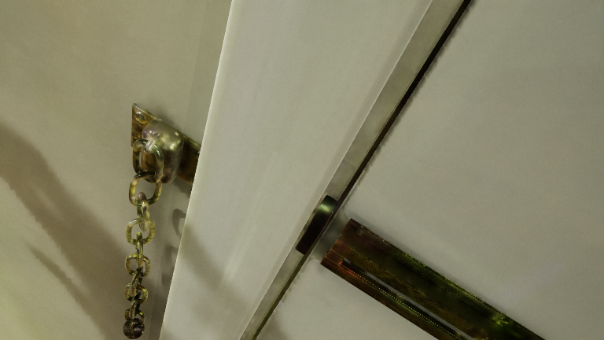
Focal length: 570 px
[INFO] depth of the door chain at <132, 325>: 35.8 centimetres
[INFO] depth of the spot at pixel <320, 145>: 17.1 centimetres
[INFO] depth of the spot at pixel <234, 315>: 28.9 centimetres
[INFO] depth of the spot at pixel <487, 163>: 15.8 centimetres
